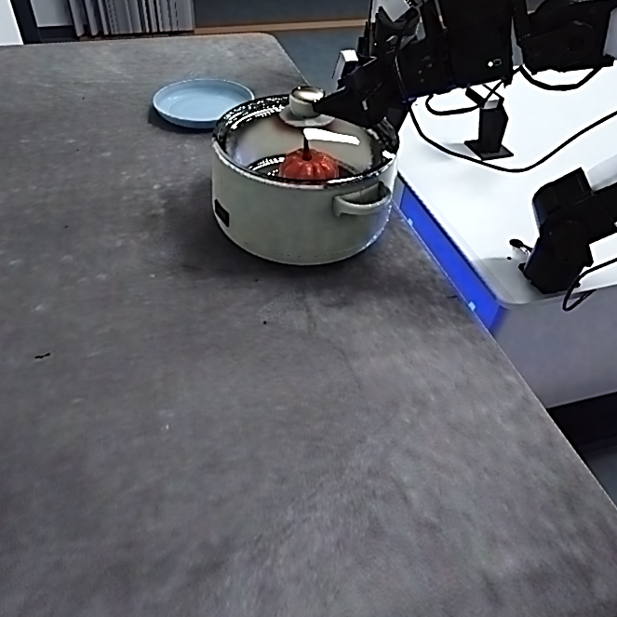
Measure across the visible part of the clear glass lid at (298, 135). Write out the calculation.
Actual size ~ 23.4 cm
Edges: (213, 135), (399, 135)
Apparent size = 399 - 213 = 186 px
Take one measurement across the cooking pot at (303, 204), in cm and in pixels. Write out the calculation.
Actual size ~ 23.0 cm
Edges: (212, 197), (389, 211)
Apparent size = sqrt((389 - 212)**2 + (211 - 197)**2) = 178 px
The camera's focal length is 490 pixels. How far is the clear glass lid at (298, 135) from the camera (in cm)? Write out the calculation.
Distance from the camera = focal length * actual size / apparent size = 490 * 23.4 / 186 = 61.6 cm
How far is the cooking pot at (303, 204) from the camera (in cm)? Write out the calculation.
Distance from the camera = focal length * actual size / apparent size = 490 * 23.0 / 178 = 63.3 cm
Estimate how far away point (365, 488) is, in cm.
43.3
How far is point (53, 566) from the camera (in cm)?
38.2
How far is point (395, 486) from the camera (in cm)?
43.5
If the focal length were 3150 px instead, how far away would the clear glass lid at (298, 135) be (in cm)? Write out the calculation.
Distance from the camera = focal length * actual size / apparent size = 3150 * 23.4 / 186 = 396.3 cm
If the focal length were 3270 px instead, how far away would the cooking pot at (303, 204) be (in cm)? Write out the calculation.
Distance from the camera = focal length * actual size / apparent size = 3270 * 23.0 / 178 = 422.5 cm
